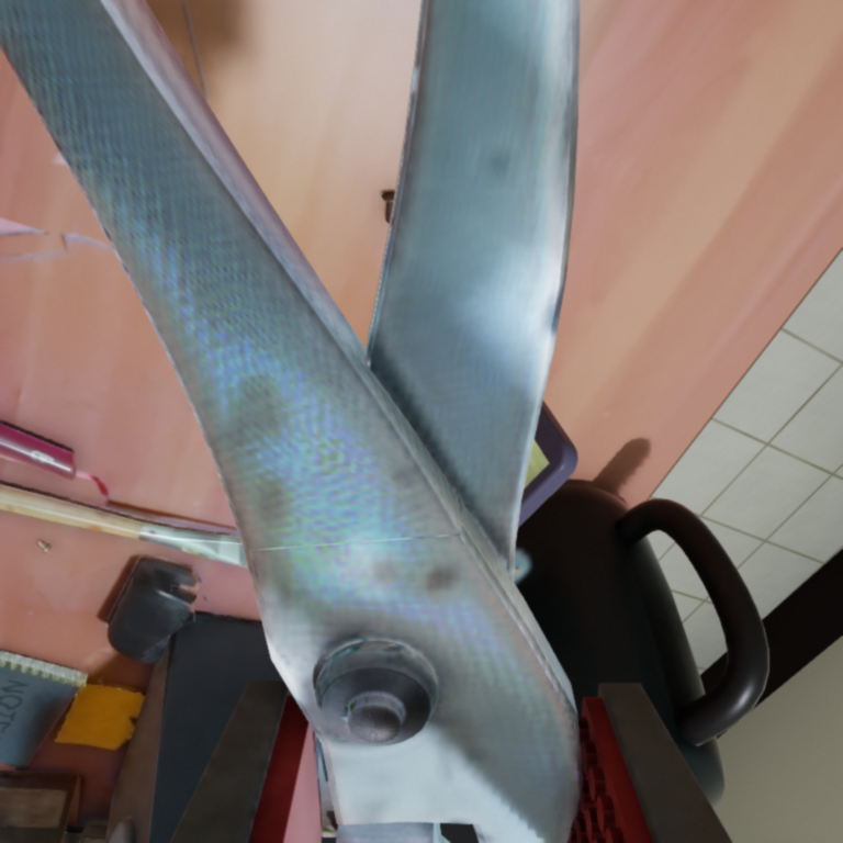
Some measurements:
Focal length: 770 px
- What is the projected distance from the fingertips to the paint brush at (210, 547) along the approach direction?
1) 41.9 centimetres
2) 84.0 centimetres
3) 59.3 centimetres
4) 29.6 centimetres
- 4) 29.6 centimetres
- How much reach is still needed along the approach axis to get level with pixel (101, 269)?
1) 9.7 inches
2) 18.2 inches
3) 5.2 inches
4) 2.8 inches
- 1) 9.7 inches
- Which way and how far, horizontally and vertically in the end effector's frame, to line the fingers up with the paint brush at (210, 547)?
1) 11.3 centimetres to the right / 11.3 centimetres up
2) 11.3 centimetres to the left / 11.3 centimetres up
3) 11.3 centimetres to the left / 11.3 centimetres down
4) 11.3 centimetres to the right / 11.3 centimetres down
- 3) 11.3 centimetres to the left / 11.3 centimetres down
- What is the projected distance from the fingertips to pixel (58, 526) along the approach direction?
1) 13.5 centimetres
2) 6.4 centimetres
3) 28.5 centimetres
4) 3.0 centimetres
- 3) 28.5 centimetres
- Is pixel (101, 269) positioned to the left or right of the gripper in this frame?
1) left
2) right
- 1) left
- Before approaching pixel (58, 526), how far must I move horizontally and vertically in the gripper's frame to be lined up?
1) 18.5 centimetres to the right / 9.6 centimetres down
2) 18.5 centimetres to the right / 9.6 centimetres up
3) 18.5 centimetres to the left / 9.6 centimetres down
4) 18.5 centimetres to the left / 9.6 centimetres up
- 3) 18.5 centimetres to the left / 9.6 centimetres down
